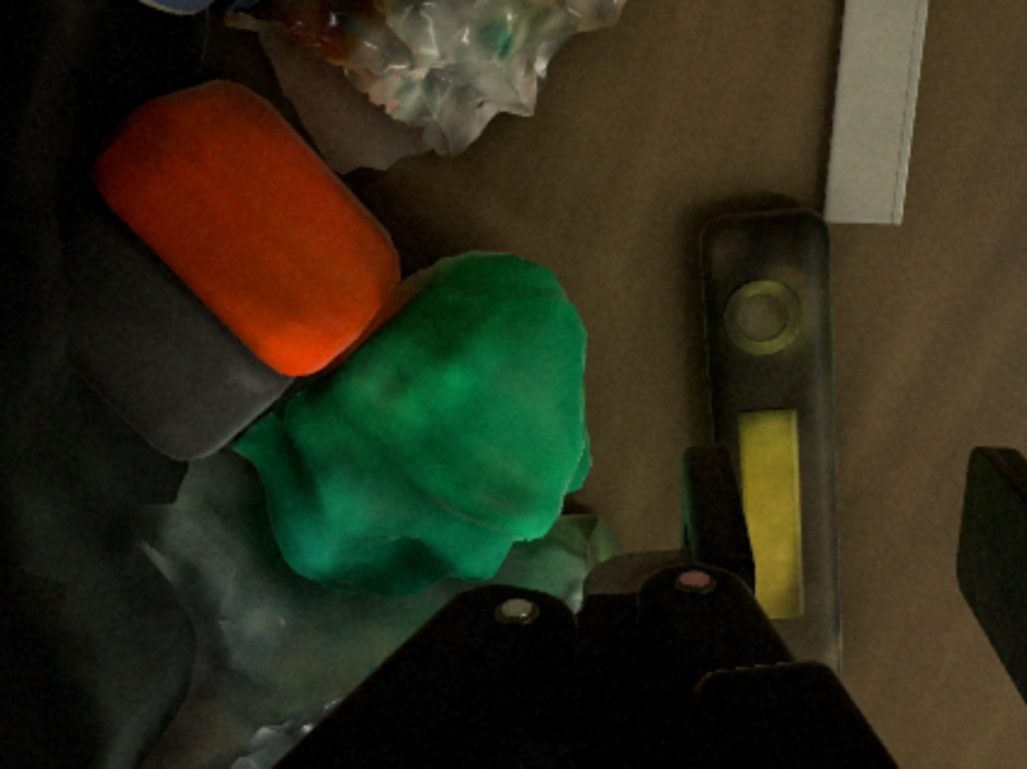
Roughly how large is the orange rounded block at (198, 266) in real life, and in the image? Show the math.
Actual span ~ 5.7 cm
Edge pixels: (80, 375), (317, 158)
Apparent span = sqrt((317 - 80)**2 + (375 - 158)**2) = 321 px
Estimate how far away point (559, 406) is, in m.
0.213
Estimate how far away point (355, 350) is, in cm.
20.6
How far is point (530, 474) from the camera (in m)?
0.217
